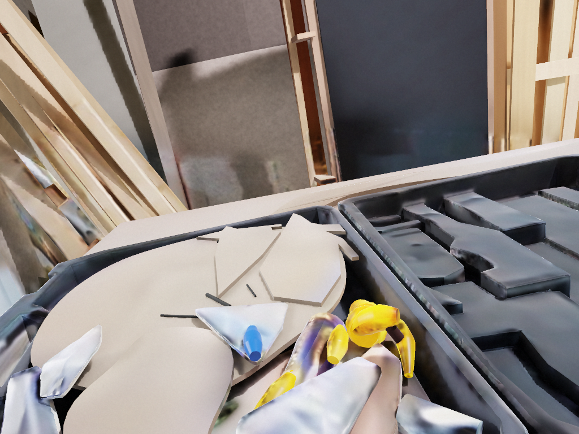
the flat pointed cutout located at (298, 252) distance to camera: 32.5 cm
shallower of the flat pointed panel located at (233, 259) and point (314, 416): point (314, 416)
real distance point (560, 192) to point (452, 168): 20.6 cm
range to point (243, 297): 27.6 cm
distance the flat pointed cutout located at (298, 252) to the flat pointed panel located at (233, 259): 5.8 cm
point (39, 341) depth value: 26.9 cm
